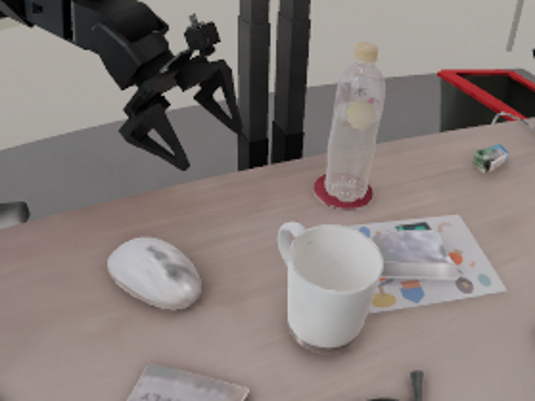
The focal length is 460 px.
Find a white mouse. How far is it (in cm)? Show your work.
Position in the image: (167, 284)
Edge pixels: (142, 300), (170, 243)
Span in the image = √((170 − 142)² + (300 − 243)²) = 64 px
True span ≈ 7.5 cm
Depth = focal length × true span / span in the image = 460 × 7.5 / 64 = 53.9 cm
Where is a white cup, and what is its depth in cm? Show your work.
Position in the image: (332, 269)
Edge pixels: (330, 224), (330, 353)
Span in the image = 353 − 224 = 129 px
True span ≈ 13.0 cm
Depth = focal length × true span / span in the image = 460 × 13.0 / 129 = 46.4 cm
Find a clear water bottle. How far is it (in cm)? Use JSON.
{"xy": [355, 156], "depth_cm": 59.1}
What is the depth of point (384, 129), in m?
2.321
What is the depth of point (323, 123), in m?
2.345
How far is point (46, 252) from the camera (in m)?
0.575
